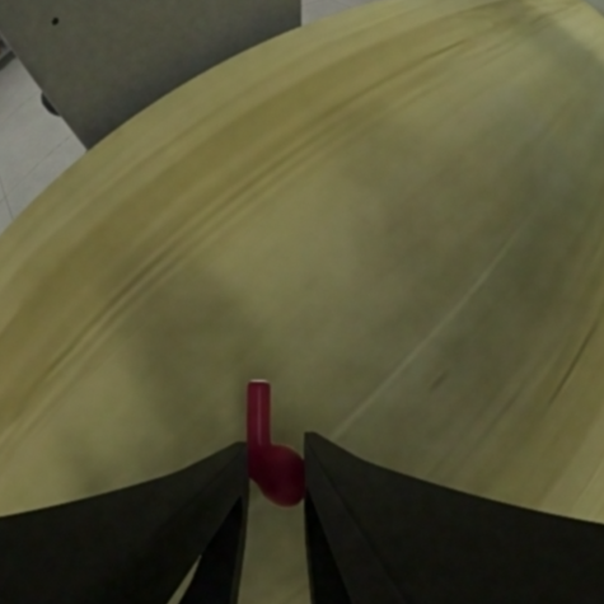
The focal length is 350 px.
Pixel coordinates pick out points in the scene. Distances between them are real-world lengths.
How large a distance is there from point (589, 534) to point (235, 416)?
0.117 meters

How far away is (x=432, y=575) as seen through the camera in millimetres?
15

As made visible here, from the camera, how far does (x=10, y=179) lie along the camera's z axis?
41.30 inches

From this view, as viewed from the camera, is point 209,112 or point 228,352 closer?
point 228,352

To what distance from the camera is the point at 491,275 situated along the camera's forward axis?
0.135 metres

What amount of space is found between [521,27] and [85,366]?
1.324 ft

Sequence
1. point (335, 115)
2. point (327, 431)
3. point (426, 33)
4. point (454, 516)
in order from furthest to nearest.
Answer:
point (426, 33), point (335, 115), point (327, 431), point (454, 516)

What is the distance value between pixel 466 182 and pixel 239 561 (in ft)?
0.556

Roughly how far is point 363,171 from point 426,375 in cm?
9.2

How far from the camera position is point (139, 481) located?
113mm

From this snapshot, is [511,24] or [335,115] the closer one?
[335,115]

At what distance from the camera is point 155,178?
148mm

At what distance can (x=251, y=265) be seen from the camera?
0.136 metres

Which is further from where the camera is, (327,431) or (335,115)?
(335,115)

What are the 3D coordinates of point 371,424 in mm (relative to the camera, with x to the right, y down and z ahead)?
(25, 44, 120)

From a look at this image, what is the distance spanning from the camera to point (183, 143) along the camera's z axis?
0.506 feet

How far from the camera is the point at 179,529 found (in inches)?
1.23

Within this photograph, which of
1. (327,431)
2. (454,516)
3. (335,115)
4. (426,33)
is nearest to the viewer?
(454,516)

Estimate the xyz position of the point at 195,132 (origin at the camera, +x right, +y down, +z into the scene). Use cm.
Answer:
(-5.2, -8.5, 15.6)

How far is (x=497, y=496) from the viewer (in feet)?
0.362

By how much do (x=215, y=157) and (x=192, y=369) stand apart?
97 millimetres

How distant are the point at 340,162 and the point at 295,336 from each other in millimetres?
81

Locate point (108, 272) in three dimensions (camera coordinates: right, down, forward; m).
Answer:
(-0.083, -0.013, 0.136)
